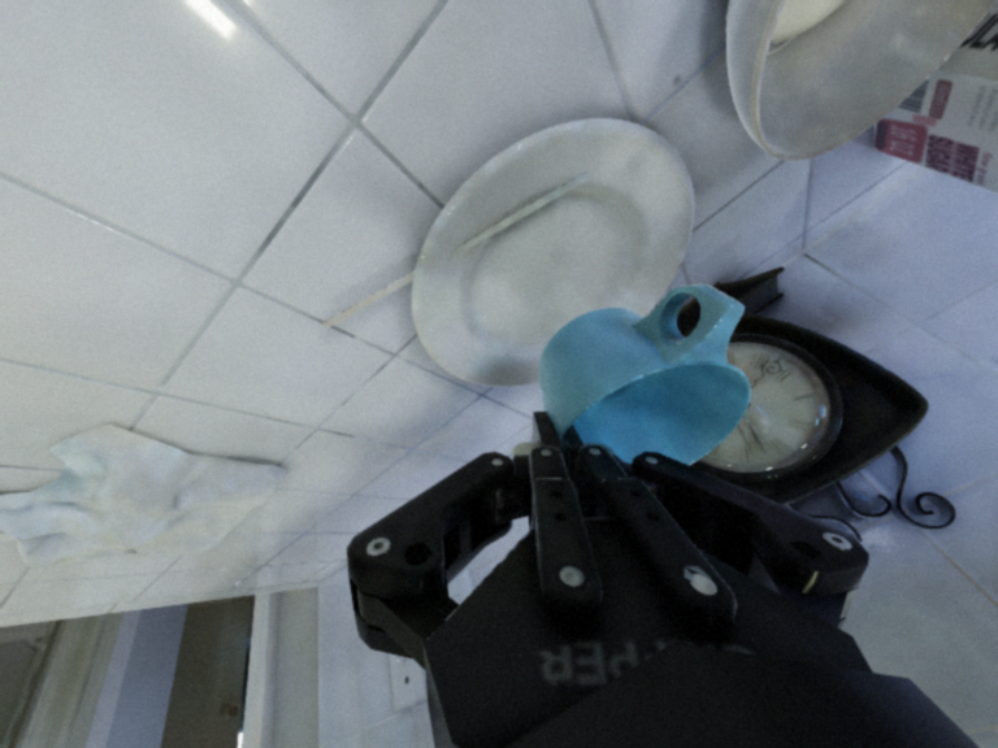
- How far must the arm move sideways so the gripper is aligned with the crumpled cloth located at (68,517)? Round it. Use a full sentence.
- The left/right displacement of the crumpled cloth located at (68,517) relative to the tool tip is 0.37 m left.
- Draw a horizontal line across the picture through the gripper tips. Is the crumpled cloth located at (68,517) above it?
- No.
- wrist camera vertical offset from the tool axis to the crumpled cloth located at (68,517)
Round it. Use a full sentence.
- The vertical component of the crumpled cloth located at (68,517)'s offset from the gripper axis, in the wrist image, is 0.11 m down.
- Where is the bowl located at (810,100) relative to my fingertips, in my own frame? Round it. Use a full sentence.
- Your fingertips get to the bowl located at (810,100) if you move the hand 0.15 m right, 0.17 m up and 0.07 m forward.
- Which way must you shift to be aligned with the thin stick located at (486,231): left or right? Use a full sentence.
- Compared with the jaws, the thin stick located at (486,231) is off to the left.
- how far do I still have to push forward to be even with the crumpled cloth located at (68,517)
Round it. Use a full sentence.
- The axial distance from the jaws to the crumpled cloth located at (68,517) is 0.08 m.
